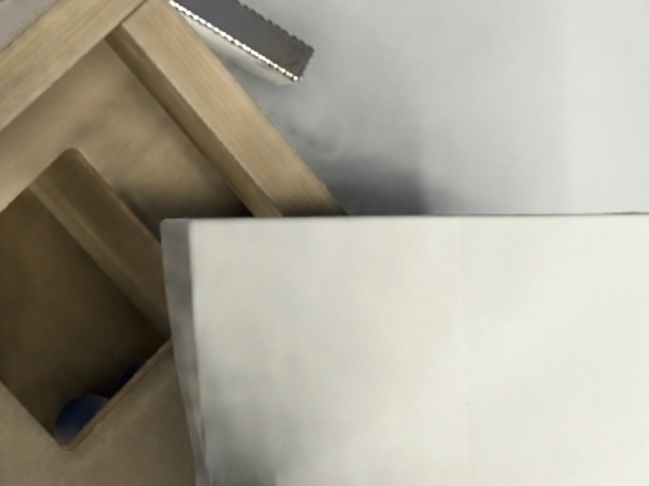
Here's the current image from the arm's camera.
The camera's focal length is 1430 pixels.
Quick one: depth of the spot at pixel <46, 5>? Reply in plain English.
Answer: The depth of the spot at pixel <46, 5> is 8.7 in.
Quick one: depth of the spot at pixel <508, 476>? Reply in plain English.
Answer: The depth of the spot at pixel <508, 476> is 8.8 in.
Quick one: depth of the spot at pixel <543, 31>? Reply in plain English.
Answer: The depth of the spot at pixel <543, 31> is 16.7 in.
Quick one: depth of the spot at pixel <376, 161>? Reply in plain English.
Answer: The depth of the spot at pixel <376, 161> is 15.7 in.
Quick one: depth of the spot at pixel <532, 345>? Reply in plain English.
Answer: The depth of the spot at pixel <532, 345> is 8.9 in.
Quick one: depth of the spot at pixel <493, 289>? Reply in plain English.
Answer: The depth of the spot at pixel <493, 289> is 8.7 in.
